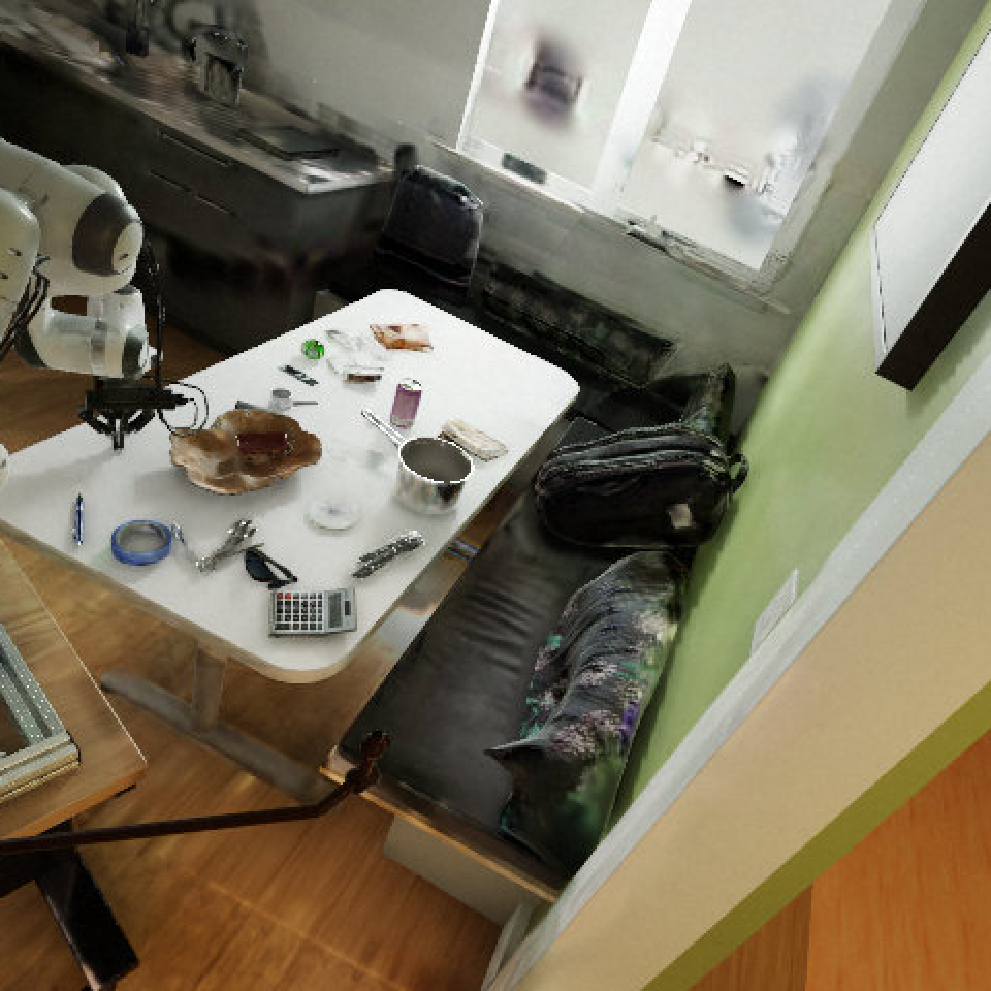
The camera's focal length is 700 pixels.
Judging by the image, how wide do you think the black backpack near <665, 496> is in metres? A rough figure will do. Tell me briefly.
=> 0.3 meters, roughly.
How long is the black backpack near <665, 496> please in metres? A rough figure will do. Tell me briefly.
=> Best guess, 0.6 meters.
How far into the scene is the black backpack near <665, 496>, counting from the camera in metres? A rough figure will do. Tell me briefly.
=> I'd say 1.9 meters.
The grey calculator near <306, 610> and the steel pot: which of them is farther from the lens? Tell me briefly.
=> The farther one is the steel pot.
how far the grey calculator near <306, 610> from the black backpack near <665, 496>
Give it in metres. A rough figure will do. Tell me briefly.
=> approx 1.0 meters
